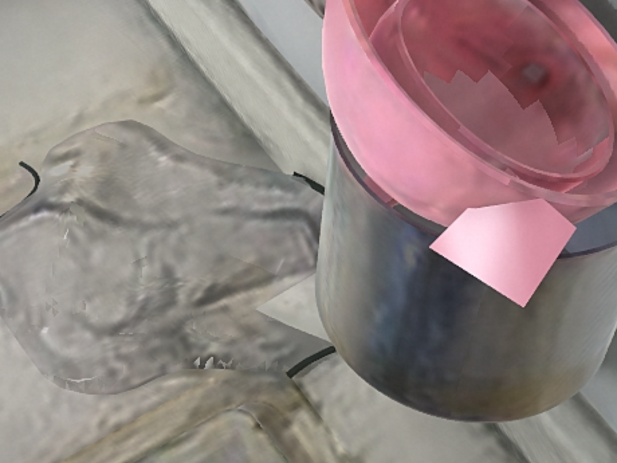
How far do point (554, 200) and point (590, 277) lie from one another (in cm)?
4.0

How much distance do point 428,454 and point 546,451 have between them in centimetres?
5.0

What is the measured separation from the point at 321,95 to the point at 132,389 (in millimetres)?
153

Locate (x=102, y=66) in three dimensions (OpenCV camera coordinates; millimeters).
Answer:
(-101, -81, 699)

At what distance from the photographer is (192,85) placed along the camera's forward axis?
692 mm

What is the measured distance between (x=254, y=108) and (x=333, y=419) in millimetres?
154

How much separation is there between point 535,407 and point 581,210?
0.093 metres

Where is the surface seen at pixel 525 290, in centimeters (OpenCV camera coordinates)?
(5.1, 1.4, 34.4)

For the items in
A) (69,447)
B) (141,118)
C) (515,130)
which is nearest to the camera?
(515,130)

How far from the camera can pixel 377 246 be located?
15.05 inches

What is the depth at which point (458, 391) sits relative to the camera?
41.4 cm

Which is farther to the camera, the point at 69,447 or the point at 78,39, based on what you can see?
the point at 78,39

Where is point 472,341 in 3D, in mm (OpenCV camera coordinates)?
(45, 30, 393)

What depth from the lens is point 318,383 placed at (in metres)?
0.596

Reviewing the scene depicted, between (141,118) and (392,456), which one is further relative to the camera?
(141,118)

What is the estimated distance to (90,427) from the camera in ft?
1.909

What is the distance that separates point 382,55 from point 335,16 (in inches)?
0.62

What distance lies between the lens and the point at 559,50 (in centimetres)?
40.1

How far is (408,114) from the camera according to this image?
337mm

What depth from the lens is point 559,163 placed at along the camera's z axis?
39.1 cm

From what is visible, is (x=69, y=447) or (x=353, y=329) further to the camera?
(x=69, y=447)

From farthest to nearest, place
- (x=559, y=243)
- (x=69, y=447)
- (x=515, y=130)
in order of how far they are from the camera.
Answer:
(x=69, y=447) → (x=515, y=130) → (x=559, y=243)

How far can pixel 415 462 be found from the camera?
0.575m
